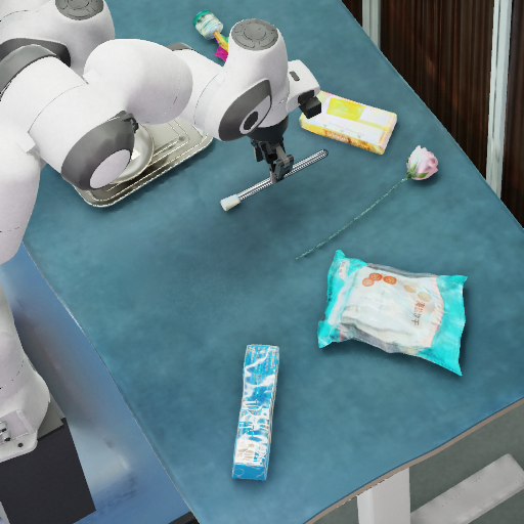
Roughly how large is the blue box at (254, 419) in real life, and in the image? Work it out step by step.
True span ~ 20.9 cm
Endpoints: (249, 478), (262, 344)
Span in the image = sqrt((262 - 249)**2 + (478 - 344)**2) = 135 px
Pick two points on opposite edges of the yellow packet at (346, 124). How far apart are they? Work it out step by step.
True span ~ 7.3 cm
Endpoints: (341, 141), (354, 101)
Span in the image = sqrt((354 - 341)**2 + (141 - 101)**2) = 42 px
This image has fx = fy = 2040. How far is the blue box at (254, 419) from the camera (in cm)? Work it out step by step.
Distance from the camera = focal length * true span / span in the image = 2040 * 20.9 / 135 = 315.8 cm
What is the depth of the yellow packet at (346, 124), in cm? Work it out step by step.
Distance from the camera = focal length * true span / span in the image = 2040 * 7.3 / 42 = 354.6 cm
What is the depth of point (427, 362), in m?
3.105
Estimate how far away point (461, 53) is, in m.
3.423
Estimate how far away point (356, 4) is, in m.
3.810
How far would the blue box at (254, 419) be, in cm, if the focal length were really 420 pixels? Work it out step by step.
Distance from the camera = focal length * true span / span in the image = 420 * 20.9 / 135 = 65.0 cm
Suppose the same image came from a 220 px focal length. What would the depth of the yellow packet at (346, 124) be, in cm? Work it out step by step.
Distance from the camera = focal length * true span / span in the image = 220 * 7.3 / 42 = 38.2 cm
